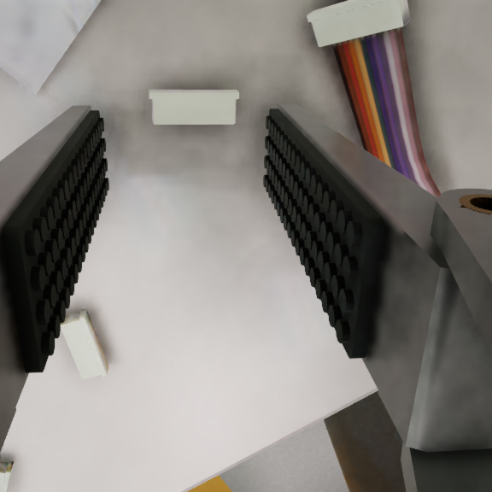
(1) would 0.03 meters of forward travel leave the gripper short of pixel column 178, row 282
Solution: nope
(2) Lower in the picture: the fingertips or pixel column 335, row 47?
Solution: the fingertips
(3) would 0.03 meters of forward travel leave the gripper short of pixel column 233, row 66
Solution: nope
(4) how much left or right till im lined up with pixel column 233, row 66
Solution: 0.013 meters right
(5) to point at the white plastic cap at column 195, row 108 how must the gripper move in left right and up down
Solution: 0.003 meters right / 0.009 meters up
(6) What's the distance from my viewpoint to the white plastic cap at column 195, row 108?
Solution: 0.134 meters
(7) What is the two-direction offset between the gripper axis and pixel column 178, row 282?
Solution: 0.003 meters left / 0.042 meters down
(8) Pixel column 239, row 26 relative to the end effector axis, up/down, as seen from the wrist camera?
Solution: 0.027 meters up
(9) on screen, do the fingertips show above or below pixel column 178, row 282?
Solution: above
